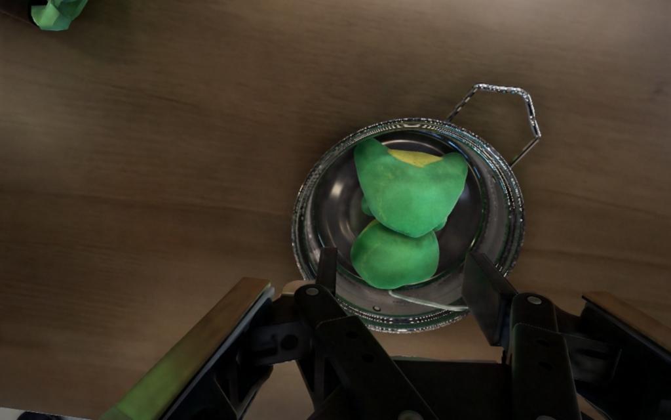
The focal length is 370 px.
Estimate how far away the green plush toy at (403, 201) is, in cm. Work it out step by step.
True size ≈ 6.1 cm
Opposite edges: (389, 288), (412, 151)
Apparent size = sqrt((412 - 389)^2 + (288 - 151)^2) = 139 px
Distance from the camera = focal length * true size / apparent size = 370 * 6.1 / 139 = 16.2 cm
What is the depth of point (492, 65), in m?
0.164
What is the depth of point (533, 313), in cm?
11.1
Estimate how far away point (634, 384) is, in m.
0.107
